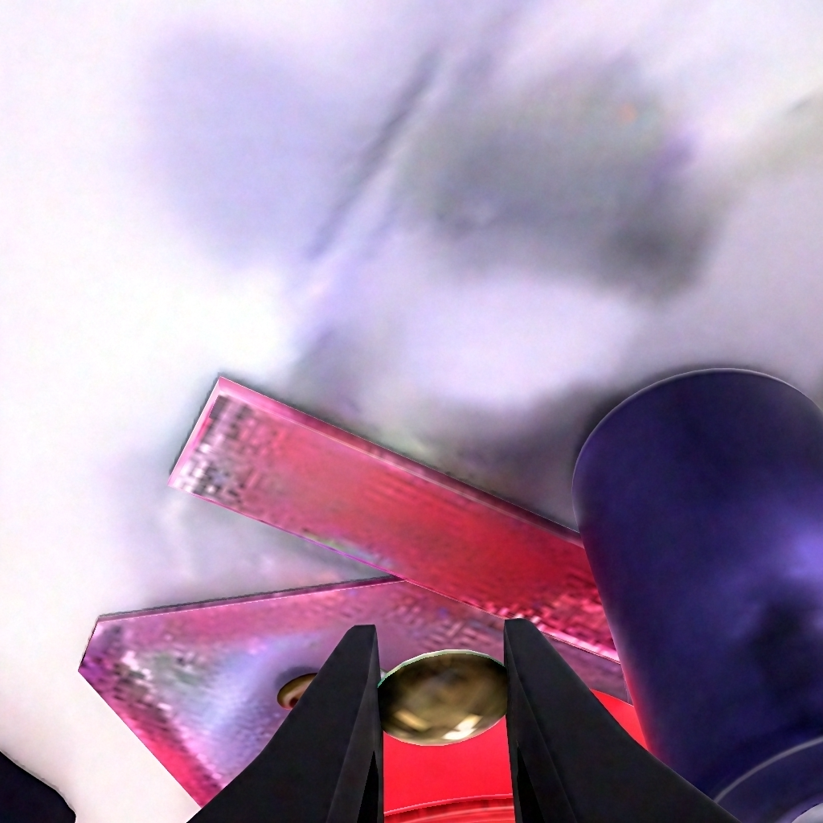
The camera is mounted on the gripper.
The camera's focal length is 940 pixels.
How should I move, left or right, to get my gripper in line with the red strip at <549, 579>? Pretty sure it's right.
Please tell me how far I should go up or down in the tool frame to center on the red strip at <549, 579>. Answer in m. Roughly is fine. Go 0.06 m down.
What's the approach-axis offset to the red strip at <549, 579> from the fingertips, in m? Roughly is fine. The red strip at <549, 579> is 0.09 m ahead.
